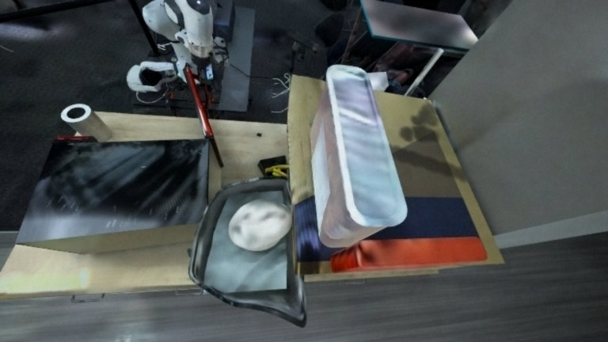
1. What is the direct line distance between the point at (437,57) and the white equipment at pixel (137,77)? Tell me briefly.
~1448 millimeters
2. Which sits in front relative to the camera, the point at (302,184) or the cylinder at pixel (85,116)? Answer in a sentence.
The point at (302,184) is in front.
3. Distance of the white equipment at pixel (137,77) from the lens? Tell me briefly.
Close to 1120 millimeters.
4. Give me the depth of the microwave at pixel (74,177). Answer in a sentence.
It's about 662 millimeters away.
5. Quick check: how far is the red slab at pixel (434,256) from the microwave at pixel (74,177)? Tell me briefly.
Somewhere around 1000 millimeters.
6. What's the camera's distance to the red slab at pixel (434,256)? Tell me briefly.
Estimated at 431 millimeters.
